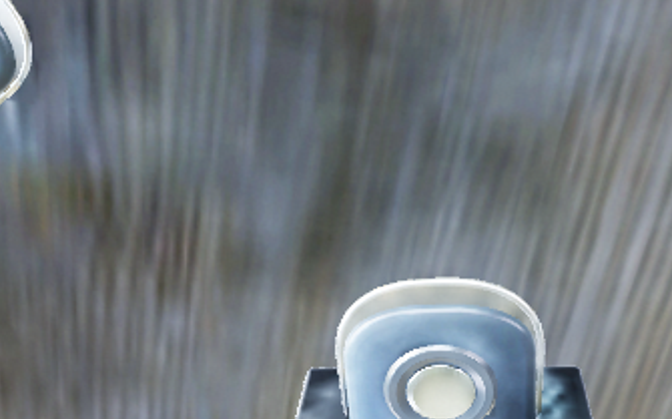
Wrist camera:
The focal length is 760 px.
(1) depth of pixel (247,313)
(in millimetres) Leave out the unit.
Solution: 173
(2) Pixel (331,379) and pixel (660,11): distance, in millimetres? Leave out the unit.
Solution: 90
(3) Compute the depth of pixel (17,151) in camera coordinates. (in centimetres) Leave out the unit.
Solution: 16.5
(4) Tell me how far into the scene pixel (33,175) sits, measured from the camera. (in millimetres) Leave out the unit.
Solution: 167
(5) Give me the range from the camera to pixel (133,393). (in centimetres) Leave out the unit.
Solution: 18.7
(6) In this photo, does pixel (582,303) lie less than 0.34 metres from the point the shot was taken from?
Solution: yes
